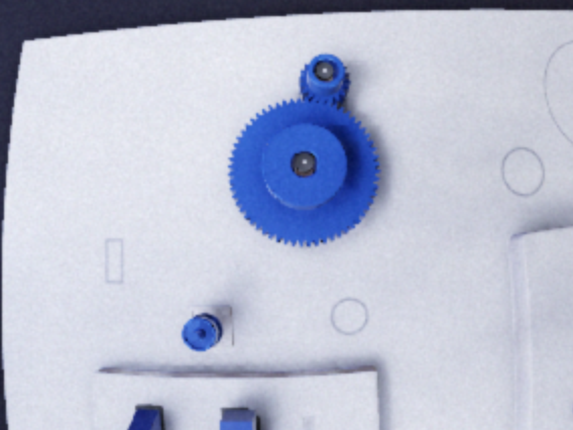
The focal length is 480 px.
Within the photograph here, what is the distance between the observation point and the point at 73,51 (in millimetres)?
214

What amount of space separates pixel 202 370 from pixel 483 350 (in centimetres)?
11.9

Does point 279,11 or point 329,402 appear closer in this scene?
point 329,402

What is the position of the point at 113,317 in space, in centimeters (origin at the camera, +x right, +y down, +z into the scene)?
(-7.3, 4.7, 19.9)

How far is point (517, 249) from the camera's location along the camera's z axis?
0.629ft

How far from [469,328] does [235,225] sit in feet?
0.36

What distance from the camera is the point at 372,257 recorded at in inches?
7.90

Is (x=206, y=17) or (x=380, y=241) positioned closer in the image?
(x=380, y=241)

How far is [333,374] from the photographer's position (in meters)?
0.19

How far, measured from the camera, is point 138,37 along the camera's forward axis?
8.44 inches

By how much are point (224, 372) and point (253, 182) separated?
8.0 centimetres

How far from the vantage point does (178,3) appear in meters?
0.22

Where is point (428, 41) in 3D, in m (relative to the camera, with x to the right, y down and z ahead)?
(0.069, -0.080, 0.212)

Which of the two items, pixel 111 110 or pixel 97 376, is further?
pixel 111 110

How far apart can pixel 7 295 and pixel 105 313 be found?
5.2 cm

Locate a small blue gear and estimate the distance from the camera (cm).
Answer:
[337, 89], 19.6 cm

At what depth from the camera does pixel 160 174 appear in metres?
0.21

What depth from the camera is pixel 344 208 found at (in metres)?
0.19
